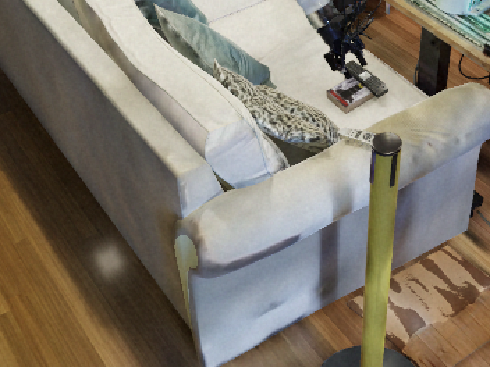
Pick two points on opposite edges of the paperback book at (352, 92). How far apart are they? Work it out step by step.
Physical span ≈ 11.7 cm
Edge pixels: (334, 103), (363, 86)
Apparent span = √((363 − 334)² + (103 − 86)²) = 34 px
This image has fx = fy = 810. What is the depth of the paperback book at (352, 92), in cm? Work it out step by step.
Depth = focal length × physical span ÷ apparent span = 810 × 11.7 ÷ 34 = 278.7 cm
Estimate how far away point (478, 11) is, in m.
2.539
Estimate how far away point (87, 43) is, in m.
2.525
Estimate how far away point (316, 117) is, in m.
2.480
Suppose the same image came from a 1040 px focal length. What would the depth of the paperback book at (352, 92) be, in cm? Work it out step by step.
Depth = focal length × physical span ÷ apparent span = 1040 × 11.7 ÷ 34 = 357.9 cm
